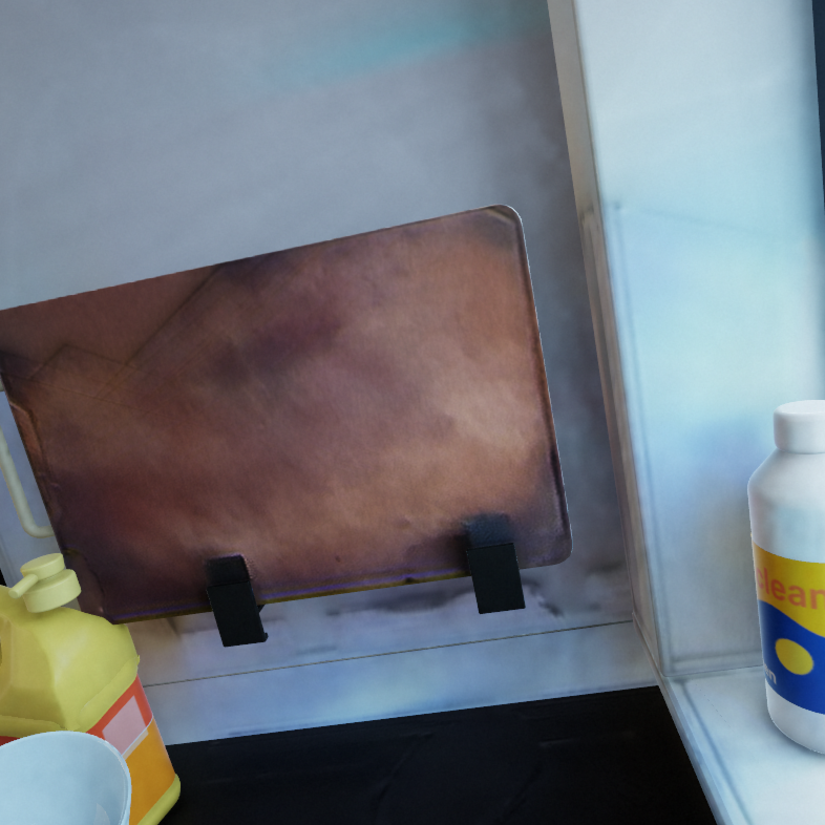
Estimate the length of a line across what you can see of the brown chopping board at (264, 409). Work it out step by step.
Real span ≈ 24.7 cm
Endpoints: (241, 258), (295, 600)
Apparent span = √((295 − 241)² + (600 − 258)²) = 346 px
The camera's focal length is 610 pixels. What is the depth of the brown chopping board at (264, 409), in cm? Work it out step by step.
Depth = focal length × real span / apparent span = 610 × 24.7 / 346 = 43.5 cm
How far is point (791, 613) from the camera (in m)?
0.327
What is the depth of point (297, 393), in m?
0.419
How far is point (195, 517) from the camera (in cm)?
44.7
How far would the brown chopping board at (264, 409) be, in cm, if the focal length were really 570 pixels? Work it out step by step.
Depth = focal length × real span / apparent span = 570 × 24.7 / 346 = 40.7 cm
